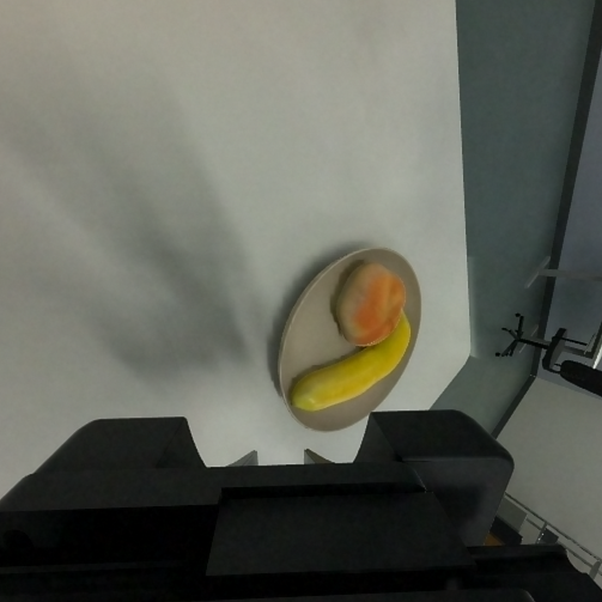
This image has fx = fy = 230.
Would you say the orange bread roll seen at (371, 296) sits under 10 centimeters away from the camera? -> No.
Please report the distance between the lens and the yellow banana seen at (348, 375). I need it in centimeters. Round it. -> Somewhere near 26 centimeters.
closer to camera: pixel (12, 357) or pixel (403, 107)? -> Pixel (12, 357) is the nearer one.
